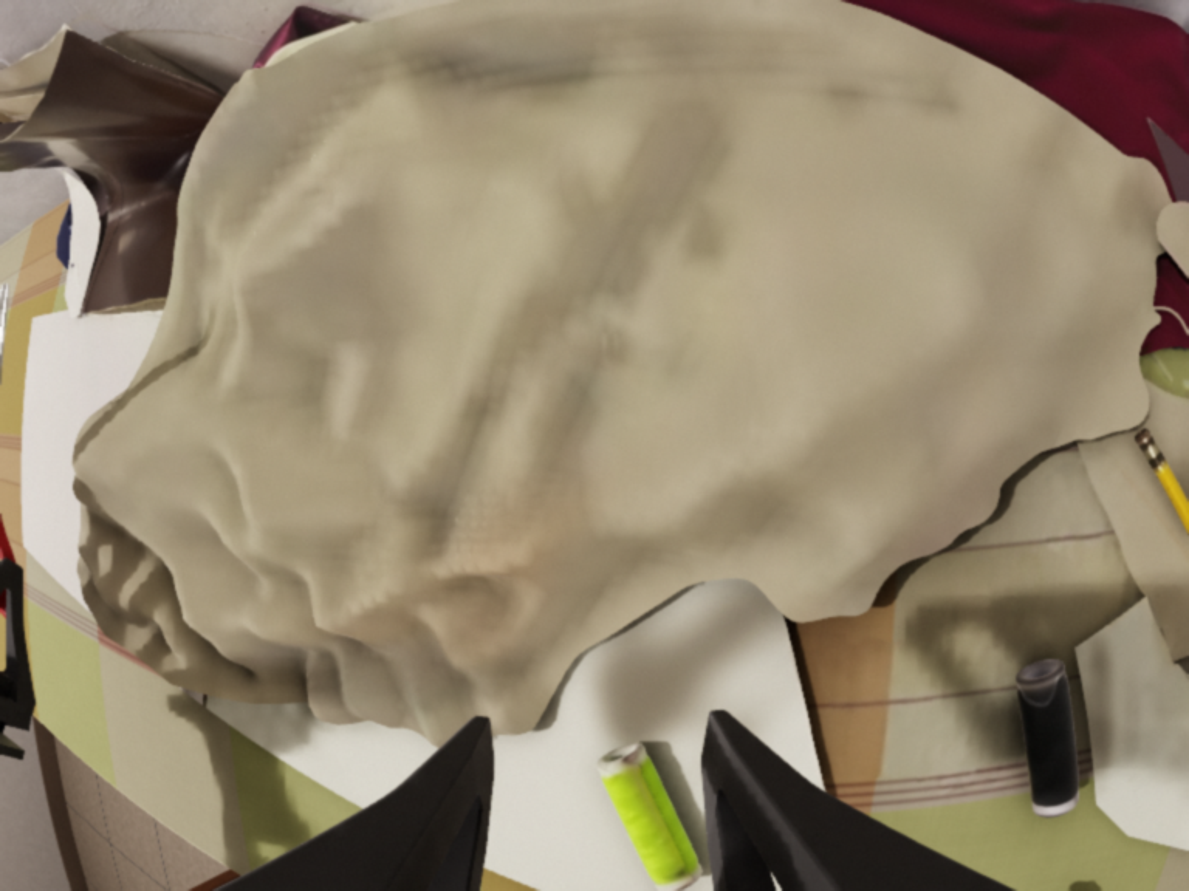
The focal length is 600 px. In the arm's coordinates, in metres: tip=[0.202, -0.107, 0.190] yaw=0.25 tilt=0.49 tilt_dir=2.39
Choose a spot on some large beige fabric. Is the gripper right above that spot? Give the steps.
Large beige fabric: pixel (863, 313)
Where the gripper would land: (686, 624)
Gap right in the image: about 0.062 m
Gap up in the image: about 0.105 m
Image right, in the arm's axes = (cos(yaw), sin(yaw)) = (cos(0.25), sin(0.25)) = (0.969, 0.247)
Image up, in the arm's axes = (-sin(yaw), cos(yaw)) = (-0.247, 0.969)
Move = gap right * image right + gap up * image up = 0.062 * (0.969, 0.247) + 0.105 * (-0.247, 0.969) = (0.034, 0.117) m
Target = tip + move = (0.202, -0.107) + (0.034, 0.117) = (0.236, 0.010) m
Length of the move = sqrt(0.034^2 + 0.117^2) = 0.122 m
Lined up (within 0.02 m)? 0.122 >= 0.02, so no
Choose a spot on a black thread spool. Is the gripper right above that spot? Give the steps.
Black thread spool: pixel (1042, 735)
Where the gripper would land: (686, 624)
Gap right in the image: about 0.145 m
Gap up in the image: about -0.045 m
Image right, in the arm's axes = (cos(yaw), sin(yaw)) = (cos(0.25), sin(0.25)) = (0.969, 0.247)
Image up, in the arm's axes = (-sin(yaw), cos(yaw)) = (-0.247, 0.969)
Move = gap right * image right + gap up * image up = 0.145 * (0.969, 0.247) + (-0.045) * (-0.247, 0.969) = (0.152, -0.008) m
Target = tip + move = (0.202, -0.107) + (0.152, -0.008) = (0.354, -0.115) m
Length of the move = sqrt(0.152^2 + (-0.008)^2) = 0.152 m
Lined up (within 0.02 m)? 0.152 >= 0.02, so no
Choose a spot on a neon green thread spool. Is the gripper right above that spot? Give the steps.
Neon green thread spool: pixel (671, 843)
Where the gripper would land: (686, 624)
Gap right in the image: about 0.000 m
Gap up in the image: about -0.089 m
Image right, in the arm's axes = (cos(yaw), sin(yaw)) = (cos(0.25), sin(0.25)) = (0.969, 0.247)
Image up, in the arm's axes = (-sin(yaw), cos(yaw)) = (-0.247, 0.969)
Move = gap right * image right + gap up * image up = 0.000 * (0.969, 0.247) + (-0.089) * (-0.247, 0.969) = (0.022, -0.086) m
Target = tip + move = (0.202, -0.107) + (0.022, -0.086) = (0.224, -0.193) m
Length of the move = sqrt(0.022^2 + (-0.086)^2) = 0.089 m
Lined up (within 0.02 m)? 0.089 >= 0.02, so no
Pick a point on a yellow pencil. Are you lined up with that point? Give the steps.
Yellow pencil: pixel (1154, 460)
Where the gripper would land: (686, 624)
Gap right in the image: about 0.204 m
Gap up in the image: about 0.060 m
Image right, in the arm's axes = (cos(yaw), sin(yaw)) = (cos(0.25), sin(0.25)) = (0.969, 0.247)
Image up, in the arm's axes = (-sin(yaw), cos(yaw)) = (-0.247, 0.969)
Move = gap right * image right + gap up * image up = 0.204 * (0.969, 0.247) + 0.060 * (-0.247, 0.969) = (0.183, 0.109) m
Target = tip + move = (0.202, -0.107) + (0.183, 0.109) = (0.385, 0.002) m
Length of the move = sqrt(0.183^2 + 0.109^2) = 0.213 m
Lined up (within 0.02 m)? 0.213 >= 0.02, so no
